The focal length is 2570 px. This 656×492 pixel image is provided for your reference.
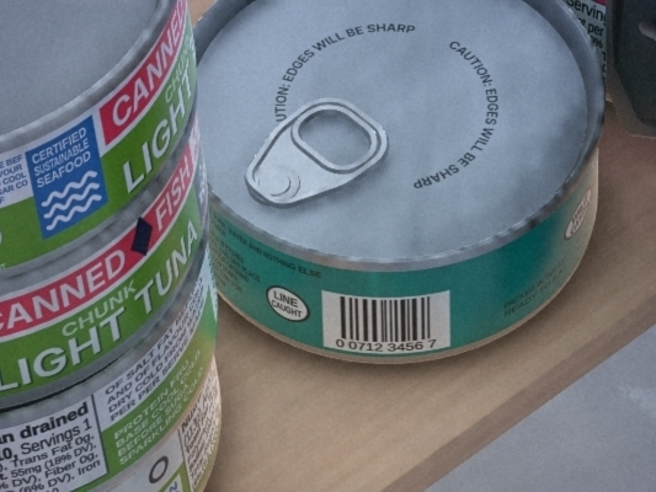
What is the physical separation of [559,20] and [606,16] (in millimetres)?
13

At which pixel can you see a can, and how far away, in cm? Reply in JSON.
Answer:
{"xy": [532, 251], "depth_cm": 48.8}

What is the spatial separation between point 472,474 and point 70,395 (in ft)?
0.844

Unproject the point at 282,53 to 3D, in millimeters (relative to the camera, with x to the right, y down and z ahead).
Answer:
(-9, -38, 512)

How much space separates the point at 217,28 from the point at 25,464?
0.398ft

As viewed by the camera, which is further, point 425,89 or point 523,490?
point 523,490

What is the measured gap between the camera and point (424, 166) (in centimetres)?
49.3

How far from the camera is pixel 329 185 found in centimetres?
48.9

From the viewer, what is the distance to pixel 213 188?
491mm

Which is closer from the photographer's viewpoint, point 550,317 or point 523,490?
point 550,317

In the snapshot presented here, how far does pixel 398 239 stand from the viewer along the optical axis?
48.2 cm

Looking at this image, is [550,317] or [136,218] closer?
[136,218]

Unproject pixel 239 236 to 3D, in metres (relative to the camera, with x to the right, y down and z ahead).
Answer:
(-0.017, -0.002, 0.487)

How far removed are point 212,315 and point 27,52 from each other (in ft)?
0.276

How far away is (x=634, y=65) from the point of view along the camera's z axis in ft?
1.659

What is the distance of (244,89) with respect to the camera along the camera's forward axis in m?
0.507

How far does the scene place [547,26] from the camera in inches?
20.27

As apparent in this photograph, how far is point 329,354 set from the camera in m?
0.500
